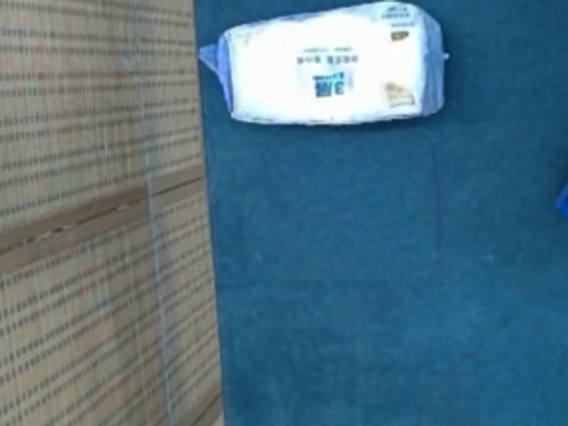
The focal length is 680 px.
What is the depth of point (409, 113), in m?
0.674
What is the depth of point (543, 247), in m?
0.743
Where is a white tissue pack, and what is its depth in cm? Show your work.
Pixel: (391, 37)
Opposite edges: (218, 79), (446, 53)
Size in the image = √((446 - 218)² + (79 - 53)²) = 229 px
Physical size ≈ 24.4 cm
Distance = focal length · physical size / size in the image = 680 · 24.4 / 229 = 72.5 cm
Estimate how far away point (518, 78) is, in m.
0.734
